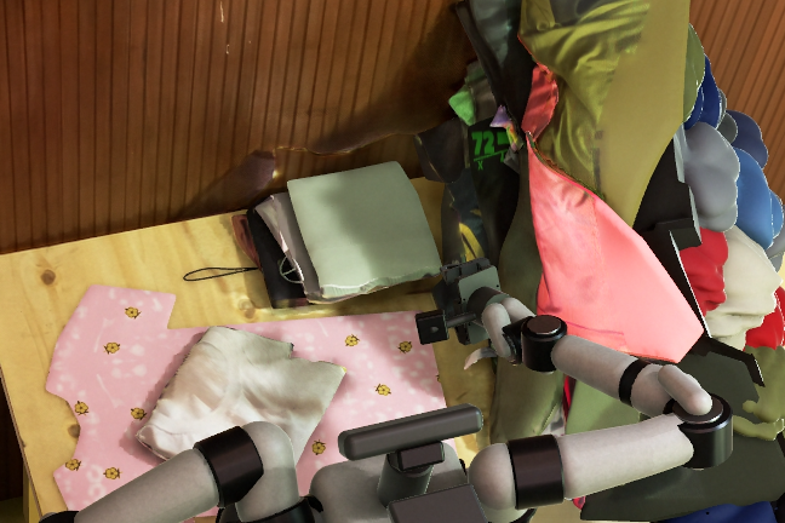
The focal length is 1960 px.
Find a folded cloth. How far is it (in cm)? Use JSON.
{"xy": [367, 231], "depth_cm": 309.4}
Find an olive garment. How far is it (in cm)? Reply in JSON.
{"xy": [624, 141], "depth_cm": 289.5}
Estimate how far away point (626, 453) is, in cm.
243.3
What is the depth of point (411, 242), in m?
3.10
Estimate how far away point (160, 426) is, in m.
2.87
